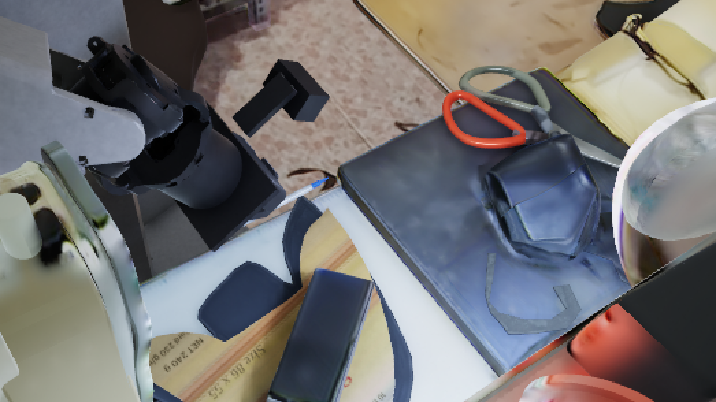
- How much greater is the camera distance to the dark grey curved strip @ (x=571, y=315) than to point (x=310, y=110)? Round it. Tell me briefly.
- My estimate is 15 cm.
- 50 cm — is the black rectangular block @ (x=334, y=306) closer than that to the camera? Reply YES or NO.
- NO.
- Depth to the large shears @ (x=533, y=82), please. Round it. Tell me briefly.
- Around 97 cm.
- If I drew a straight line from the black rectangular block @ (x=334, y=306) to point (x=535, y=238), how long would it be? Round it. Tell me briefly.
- Close to 20 cm.
